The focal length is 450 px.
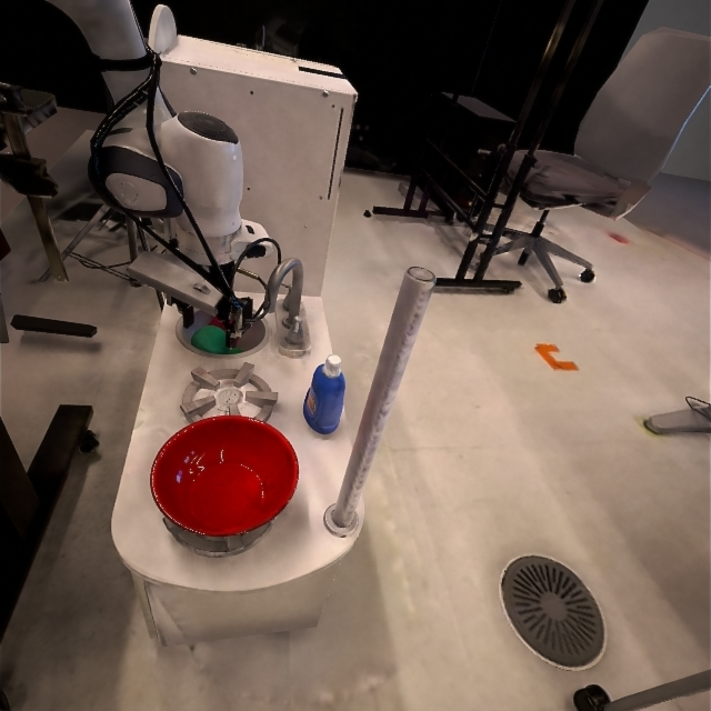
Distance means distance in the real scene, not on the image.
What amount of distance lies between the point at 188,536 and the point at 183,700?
17.70 inches

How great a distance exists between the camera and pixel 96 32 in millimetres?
511

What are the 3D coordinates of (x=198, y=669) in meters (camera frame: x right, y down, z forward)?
(-0.272, 0.543, 0.775)

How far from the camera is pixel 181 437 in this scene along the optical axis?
524 millimetres

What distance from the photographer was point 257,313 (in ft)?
2.356

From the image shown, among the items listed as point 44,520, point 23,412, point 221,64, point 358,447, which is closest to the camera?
point 358,447

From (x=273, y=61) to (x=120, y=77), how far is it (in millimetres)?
354

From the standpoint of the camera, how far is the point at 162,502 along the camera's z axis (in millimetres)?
459

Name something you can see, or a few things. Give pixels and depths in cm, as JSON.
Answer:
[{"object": "red bowl", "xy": [251, 484], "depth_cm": 54.6}, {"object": "blue bottle", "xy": [316, 408], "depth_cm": 63.4}, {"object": "green ball", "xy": [213, 333], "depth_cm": 75.6}, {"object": "toy tap spout", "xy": [281, 271], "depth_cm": 69.0}]

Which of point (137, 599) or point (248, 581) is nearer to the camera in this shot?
point (248, 581)

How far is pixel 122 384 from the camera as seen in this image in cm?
121.4

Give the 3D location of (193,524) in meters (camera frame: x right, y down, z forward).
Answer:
(-0.175, 0.183, 0.484)

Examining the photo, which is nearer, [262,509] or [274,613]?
[262,509]

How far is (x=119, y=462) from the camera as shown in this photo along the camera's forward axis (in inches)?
40.92

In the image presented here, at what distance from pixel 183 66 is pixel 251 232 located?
0.840ft

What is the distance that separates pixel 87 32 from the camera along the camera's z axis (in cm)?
51.2

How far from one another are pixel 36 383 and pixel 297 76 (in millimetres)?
1000

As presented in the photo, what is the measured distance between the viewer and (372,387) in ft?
1.355
